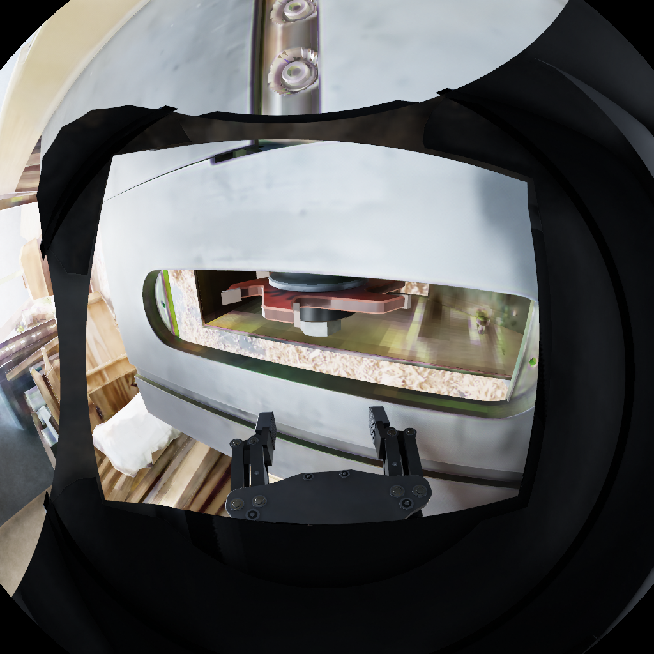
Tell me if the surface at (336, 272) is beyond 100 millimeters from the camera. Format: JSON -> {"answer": true}
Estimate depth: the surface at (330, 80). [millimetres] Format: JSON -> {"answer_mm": 131}
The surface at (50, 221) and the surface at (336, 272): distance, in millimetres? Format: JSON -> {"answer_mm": 173}
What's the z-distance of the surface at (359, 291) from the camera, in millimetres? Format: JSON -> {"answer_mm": 206}
